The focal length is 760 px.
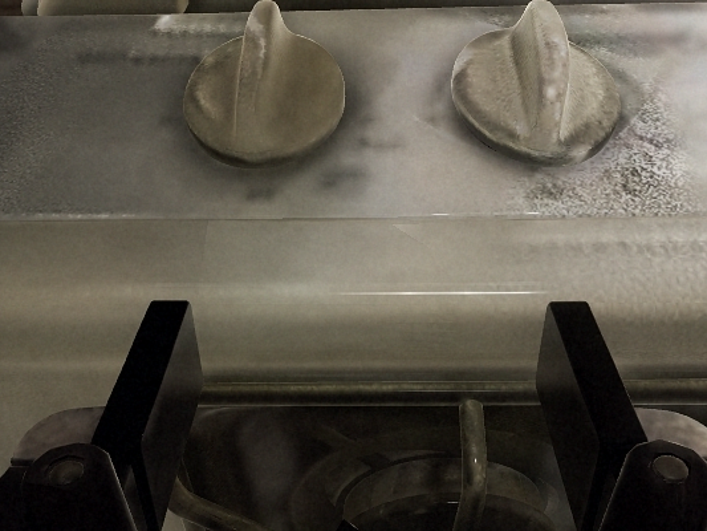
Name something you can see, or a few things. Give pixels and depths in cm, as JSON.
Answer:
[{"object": "burner grate", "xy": [495, 394], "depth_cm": 24.7}, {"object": "burner knob", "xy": [255, 116], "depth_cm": 22.4}]

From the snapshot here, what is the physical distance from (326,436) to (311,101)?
0.130m

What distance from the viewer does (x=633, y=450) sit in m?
0.103

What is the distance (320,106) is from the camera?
0.795ft

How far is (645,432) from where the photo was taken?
113 millimetres

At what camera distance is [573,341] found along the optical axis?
0.127 meters

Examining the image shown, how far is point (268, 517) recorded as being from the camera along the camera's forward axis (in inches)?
13.42

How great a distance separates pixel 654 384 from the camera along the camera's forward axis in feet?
0.810

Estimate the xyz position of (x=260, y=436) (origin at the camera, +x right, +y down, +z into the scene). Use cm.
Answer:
(-3.6, 6.6, 29.5)

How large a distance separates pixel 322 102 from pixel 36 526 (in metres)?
0.173

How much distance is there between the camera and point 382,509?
0.295 meters

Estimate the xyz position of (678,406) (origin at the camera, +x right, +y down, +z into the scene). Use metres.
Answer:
(0.119, 0.052, 0.277)

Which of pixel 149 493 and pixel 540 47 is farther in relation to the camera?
pixel 540 47

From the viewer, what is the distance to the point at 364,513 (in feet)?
0.985

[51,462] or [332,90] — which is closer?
[51,462]

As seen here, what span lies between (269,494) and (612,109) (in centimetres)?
20.8

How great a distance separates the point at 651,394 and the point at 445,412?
0.074 metres

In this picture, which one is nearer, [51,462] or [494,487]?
[51,462]
